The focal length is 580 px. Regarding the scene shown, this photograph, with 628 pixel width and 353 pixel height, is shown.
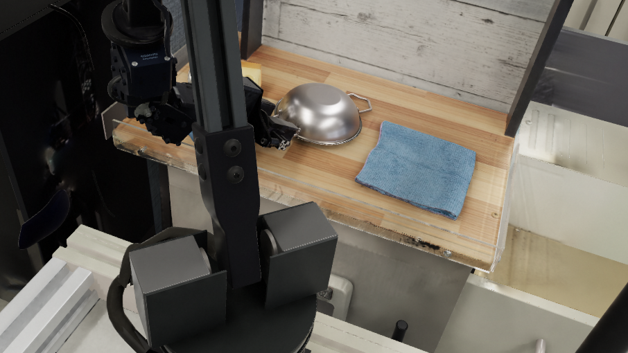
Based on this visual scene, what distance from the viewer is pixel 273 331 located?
0.323 m

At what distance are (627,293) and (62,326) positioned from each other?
0.413m

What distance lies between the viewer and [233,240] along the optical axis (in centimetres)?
29.6

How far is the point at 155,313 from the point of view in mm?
288

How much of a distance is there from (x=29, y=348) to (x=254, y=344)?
202 millimetres

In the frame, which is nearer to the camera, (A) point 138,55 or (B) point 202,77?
(B) point 202,77

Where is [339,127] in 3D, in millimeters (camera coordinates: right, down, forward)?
(27, -50, 590)

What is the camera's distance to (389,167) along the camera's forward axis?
1.877ft

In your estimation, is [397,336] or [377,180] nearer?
[377,180]

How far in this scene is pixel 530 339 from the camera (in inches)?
23.60

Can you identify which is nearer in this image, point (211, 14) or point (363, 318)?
point (211, 14)

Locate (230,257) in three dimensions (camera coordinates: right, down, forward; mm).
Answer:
(-43, 42, 298)

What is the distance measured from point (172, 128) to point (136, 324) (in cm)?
16.6

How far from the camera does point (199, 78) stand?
266 mm

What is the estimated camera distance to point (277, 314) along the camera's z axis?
0.332 metres

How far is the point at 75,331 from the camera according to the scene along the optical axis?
46.9 centimetres

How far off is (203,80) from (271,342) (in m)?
0.149
